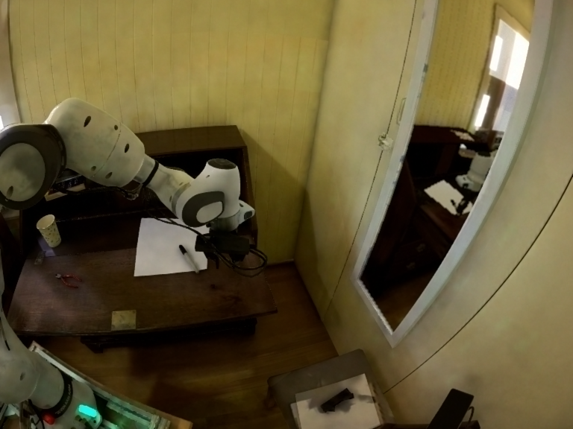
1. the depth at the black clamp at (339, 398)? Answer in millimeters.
801 millimetres.
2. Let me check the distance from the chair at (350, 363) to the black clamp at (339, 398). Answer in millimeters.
175 millimetres.
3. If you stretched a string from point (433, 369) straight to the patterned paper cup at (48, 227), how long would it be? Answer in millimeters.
1476 millimetres.
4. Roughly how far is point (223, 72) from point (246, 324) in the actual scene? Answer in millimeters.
1276 millimetres.
